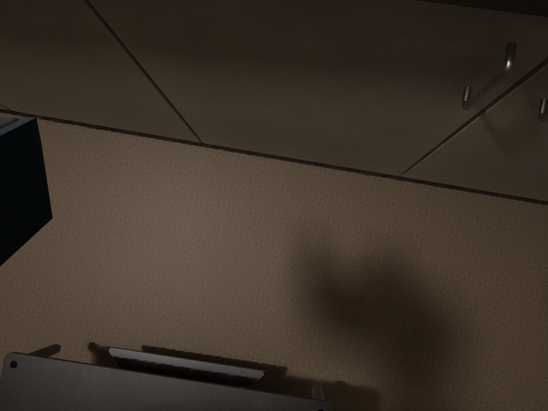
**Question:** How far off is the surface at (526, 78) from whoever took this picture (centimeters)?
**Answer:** 49.3 centimeters.

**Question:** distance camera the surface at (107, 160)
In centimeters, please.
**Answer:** Close to 120.3 centimeters.

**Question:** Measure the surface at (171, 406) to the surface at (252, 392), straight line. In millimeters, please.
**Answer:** approx 140 millimeters

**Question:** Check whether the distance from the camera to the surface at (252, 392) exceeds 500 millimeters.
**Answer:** Yes.

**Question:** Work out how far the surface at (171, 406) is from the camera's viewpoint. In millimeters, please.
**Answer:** Estimated at 864 millimeters.

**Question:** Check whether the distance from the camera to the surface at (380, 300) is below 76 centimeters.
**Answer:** No.

